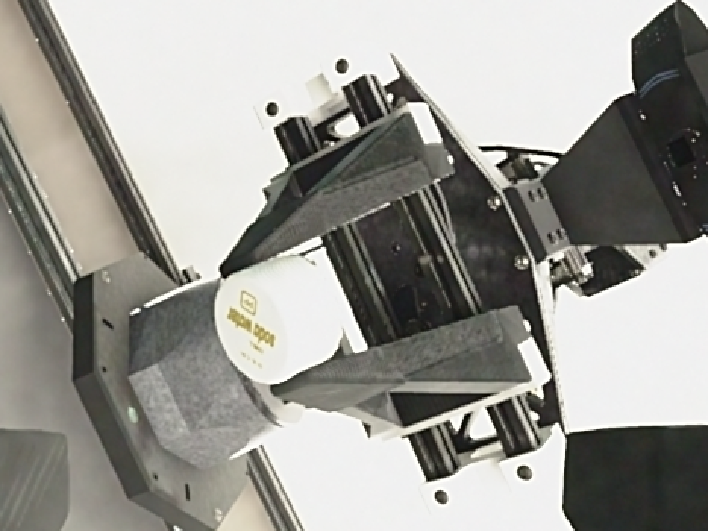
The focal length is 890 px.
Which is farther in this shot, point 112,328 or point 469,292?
point 112,328

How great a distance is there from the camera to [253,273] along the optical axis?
0.732 ft

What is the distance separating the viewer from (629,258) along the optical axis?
444mm

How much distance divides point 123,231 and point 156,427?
0.23 metres

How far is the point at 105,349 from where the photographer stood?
0.59m

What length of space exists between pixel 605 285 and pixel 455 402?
0.670 feet

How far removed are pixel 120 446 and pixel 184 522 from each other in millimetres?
83

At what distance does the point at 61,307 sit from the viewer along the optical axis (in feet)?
2.06

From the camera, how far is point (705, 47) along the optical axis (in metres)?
0.30

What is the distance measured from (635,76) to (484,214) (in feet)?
0.23

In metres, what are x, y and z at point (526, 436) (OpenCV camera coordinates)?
(0.053, 0.052, 0.282)

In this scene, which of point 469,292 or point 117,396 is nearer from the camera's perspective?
point 469,292

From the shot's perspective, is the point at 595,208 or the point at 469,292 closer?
the point at 469,292

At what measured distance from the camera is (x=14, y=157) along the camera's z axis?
0.62 meters

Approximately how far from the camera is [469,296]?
0.939ft

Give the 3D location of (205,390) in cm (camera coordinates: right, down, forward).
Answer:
(-10.1, 8.5, 60.4)

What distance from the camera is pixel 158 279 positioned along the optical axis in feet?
2.34
